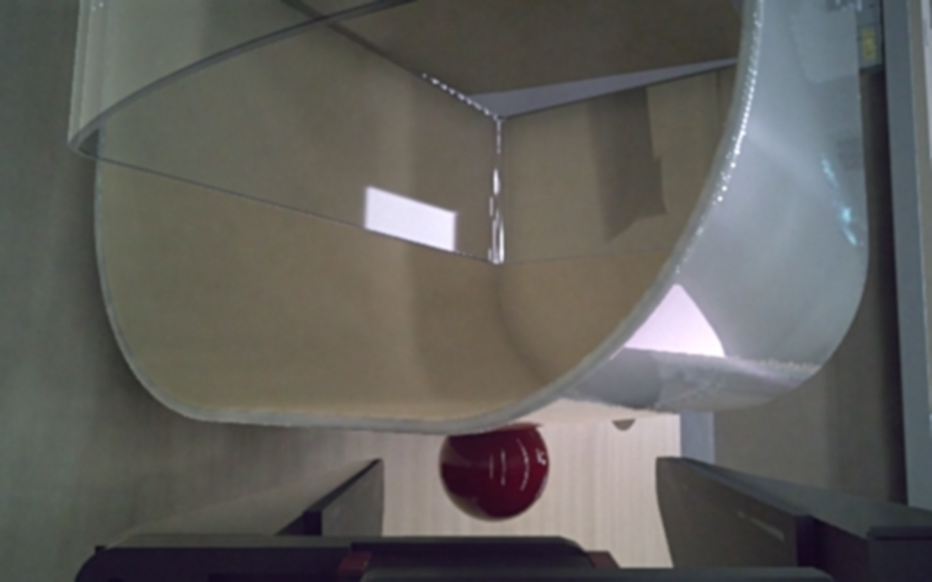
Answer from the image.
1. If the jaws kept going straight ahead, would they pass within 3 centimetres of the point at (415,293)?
No.
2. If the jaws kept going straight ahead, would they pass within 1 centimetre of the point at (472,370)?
No.
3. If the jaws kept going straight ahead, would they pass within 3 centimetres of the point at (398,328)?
No.
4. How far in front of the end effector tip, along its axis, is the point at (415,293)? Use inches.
2.2 inches more.
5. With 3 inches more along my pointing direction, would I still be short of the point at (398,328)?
No.
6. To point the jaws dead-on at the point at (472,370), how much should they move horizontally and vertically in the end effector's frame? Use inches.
Move 0.5 inches left and 1.3 inches up.
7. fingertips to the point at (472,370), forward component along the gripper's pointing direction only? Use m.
Approximately 0.055 metres.
